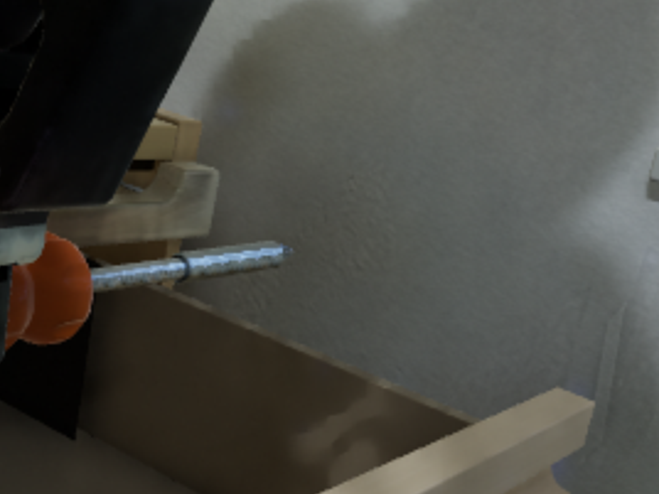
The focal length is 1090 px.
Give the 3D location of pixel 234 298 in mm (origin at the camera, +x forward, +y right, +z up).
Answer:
(704, -60, -33)

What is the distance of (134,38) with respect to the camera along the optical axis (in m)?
0.205

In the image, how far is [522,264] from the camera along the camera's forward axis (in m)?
0.585

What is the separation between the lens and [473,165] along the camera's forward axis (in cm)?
59.9

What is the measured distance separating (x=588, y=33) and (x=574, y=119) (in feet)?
0.146

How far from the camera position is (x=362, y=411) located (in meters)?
0.487

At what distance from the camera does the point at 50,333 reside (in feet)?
0.925

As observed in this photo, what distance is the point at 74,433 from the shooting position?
0.582 m

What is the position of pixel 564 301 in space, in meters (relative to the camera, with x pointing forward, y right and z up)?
(0.572, 0.125, -0.029)

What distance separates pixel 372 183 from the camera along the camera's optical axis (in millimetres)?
638

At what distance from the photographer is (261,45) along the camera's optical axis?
0.679 m

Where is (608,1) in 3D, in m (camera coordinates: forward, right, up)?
(0.549, 0.143, 0.125)

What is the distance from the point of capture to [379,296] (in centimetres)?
64.0
